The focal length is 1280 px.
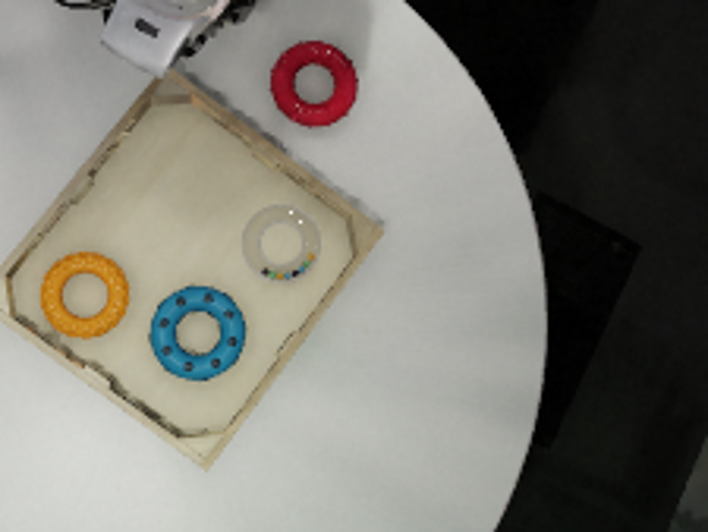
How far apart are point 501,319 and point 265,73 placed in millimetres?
368

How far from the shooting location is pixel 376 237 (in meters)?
1.33

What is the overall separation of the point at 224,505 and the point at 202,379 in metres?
0.13

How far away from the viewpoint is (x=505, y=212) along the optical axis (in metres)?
1.41

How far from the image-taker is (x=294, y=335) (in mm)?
1312

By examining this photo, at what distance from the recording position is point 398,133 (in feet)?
4.58

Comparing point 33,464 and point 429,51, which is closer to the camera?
point 33,464

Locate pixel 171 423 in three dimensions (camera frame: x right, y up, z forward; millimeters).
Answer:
(-186, -161, 1340)

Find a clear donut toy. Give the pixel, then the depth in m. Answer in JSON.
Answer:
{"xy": [259, 266], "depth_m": 1.341}

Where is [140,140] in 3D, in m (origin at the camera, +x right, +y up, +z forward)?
(-0.223, 0.132, 1.357)

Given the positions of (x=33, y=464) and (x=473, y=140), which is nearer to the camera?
(x=33, y=464)

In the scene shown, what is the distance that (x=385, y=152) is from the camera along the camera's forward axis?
1393mm

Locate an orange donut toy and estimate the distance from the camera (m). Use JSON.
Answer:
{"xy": [118, 297], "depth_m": 1.319}

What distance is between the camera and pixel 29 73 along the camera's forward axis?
1.35m

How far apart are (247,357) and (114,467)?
0.17 meters

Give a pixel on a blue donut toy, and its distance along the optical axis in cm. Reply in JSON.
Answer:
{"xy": [224, 347], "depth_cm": 132.5}

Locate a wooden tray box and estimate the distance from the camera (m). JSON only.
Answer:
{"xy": [180, 231], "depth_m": 1.355}

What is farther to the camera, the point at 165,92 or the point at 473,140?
the point at 473,140

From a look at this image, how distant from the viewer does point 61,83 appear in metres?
1.35

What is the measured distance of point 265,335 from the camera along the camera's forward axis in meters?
1.36

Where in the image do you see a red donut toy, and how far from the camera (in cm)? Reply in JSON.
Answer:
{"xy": [306, 48], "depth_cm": 136.2}

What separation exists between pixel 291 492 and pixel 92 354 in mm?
249
